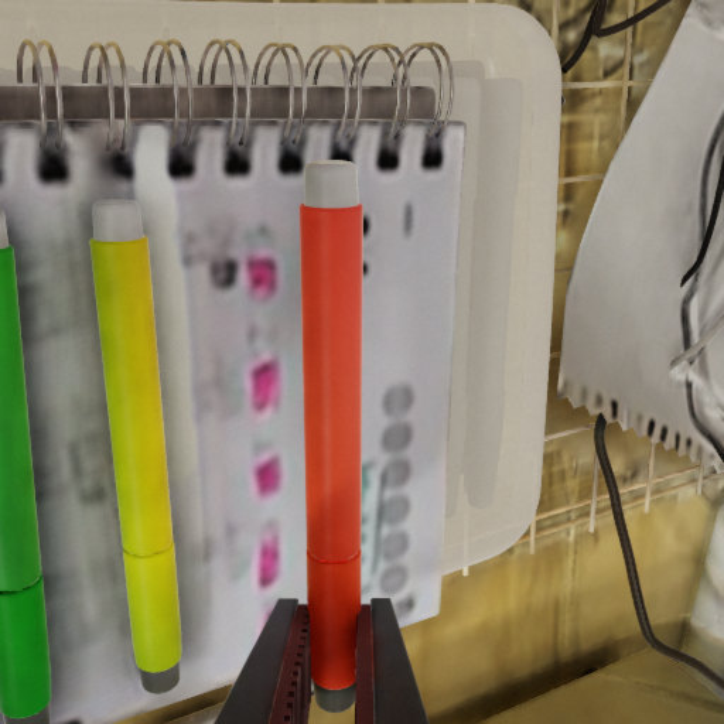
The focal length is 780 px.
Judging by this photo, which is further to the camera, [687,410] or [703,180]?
[687,410]

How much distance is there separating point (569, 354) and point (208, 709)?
0.20 meters

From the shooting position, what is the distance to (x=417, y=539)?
233 mm

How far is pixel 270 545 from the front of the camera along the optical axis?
0.685ft

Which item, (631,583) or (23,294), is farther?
(631,583)

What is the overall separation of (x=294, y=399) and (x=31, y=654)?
0.08 m

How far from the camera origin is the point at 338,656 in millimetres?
169

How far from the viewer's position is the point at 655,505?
1.369ft

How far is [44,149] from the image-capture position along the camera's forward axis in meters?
0.15

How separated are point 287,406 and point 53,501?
5.9cm

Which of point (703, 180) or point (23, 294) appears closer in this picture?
point (23, 294)

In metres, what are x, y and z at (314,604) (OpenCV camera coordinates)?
(-0.010, 0.052, 0.167)

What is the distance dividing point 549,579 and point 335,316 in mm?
296

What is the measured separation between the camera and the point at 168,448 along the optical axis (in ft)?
0.61

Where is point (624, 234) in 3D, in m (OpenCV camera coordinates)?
(0.103, -0.050, 0.308)

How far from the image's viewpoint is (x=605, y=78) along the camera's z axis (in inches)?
12.58

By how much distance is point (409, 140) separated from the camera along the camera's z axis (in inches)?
7.53
